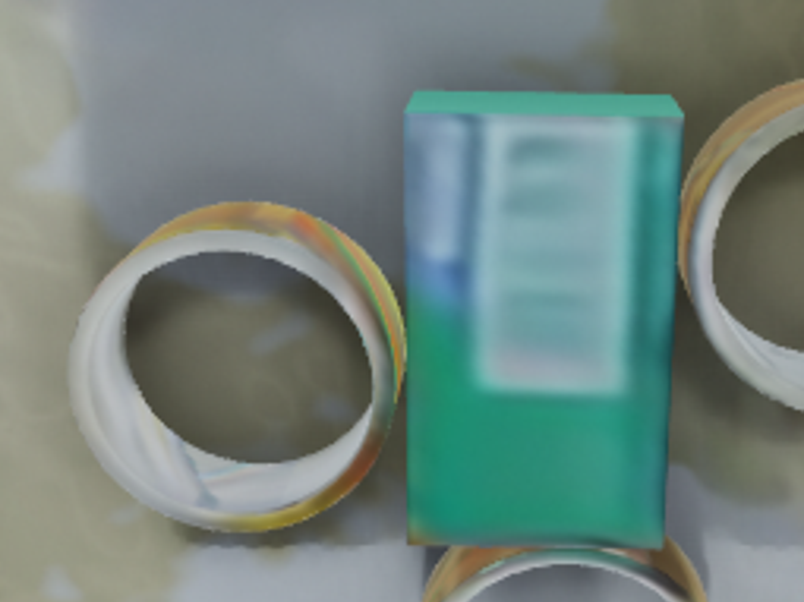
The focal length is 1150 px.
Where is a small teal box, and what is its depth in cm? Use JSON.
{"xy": [600, 212], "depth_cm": 12.1}
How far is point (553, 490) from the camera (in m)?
0.128
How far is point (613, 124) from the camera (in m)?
0.119
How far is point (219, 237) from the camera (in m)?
0.123
